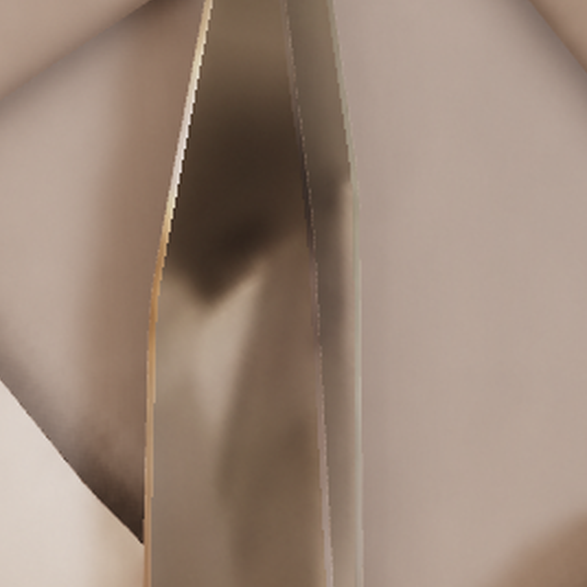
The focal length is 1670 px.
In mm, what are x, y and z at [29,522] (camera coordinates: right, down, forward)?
(-32, 28, 200)

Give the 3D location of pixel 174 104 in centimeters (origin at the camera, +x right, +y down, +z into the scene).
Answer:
(-1.6, -2.5, 22.3)

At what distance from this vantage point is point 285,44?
0.547 feet

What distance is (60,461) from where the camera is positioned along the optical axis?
203 millimetres

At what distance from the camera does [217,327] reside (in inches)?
6.51

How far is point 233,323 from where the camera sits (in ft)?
0.543

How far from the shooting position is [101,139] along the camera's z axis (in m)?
0.222

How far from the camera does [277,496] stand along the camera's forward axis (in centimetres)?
16.5

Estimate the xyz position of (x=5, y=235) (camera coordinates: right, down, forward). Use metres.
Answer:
(-0.038, -0.008, 0.219)

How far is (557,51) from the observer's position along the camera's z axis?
8.86 inches

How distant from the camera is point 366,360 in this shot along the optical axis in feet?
0.705

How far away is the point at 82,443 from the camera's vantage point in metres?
0.212
